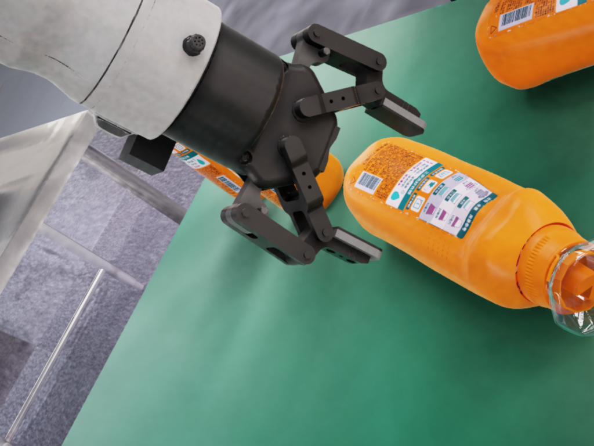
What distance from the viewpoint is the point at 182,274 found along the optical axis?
1107 mm

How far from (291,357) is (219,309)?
0.18 m

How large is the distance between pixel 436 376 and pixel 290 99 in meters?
0.25

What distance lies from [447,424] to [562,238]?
0.530 ft

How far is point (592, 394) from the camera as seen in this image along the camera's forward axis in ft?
1.84

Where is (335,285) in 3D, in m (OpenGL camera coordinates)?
(0.036, -0.059, -0.842)

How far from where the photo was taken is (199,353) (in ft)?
3.17

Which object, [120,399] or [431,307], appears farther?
[120,399]

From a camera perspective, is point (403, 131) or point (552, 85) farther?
point (552, 85)

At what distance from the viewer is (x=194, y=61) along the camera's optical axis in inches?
19.11

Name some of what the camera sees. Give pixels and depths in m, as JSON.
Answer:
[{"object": "orange bottle", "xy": [499, 262], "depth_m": 0.596}]

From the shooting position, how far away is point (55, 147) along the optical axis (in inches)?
72.53

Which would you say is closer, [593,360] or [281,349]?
[593,360]

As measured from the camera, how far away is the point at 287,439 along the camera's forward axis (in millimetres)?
770

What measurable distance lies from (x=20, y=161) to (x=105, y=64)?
5.335ft

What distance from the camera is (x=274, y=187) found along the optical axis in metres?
0.54

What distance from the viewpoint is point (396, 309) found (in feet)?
2.48

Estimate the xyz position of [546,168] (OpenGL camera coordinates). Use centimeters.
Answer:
(19.8, 4.3, -70.9)
